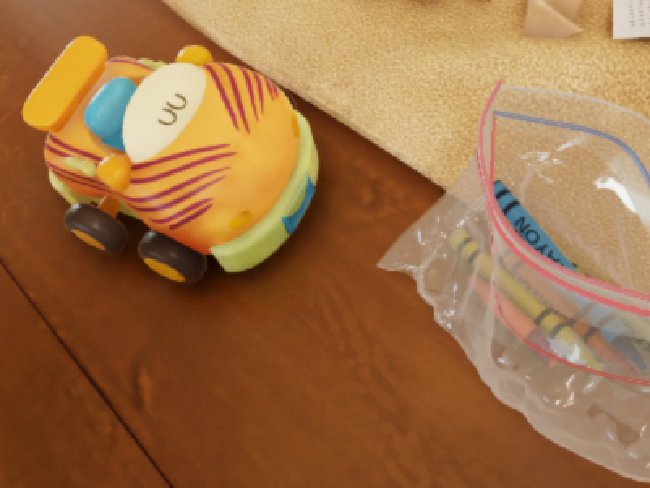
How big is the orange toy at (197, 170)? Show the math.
True size ≈ 12.7 cm
Edges: (30, 93), (301, 219)
Apparent size = sqrt((301 - 30)^2 + (219 - 93)^2) = 299 px
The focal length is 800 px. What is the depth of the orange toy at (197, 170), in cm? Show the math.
Depth = focal length * true size / apparent size = 800 * 12.7 / 299 = 34.0 cm
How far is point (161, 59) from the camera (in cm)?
43.0
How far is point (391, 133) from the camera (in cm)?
35.3
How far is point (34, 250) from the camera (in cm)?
37.7
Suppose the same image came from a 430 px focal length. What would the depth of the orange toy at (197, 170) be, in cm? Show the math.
Depth = focal length * true size / apparent size = 430 * 12.7 / 299 = 18.3 cm
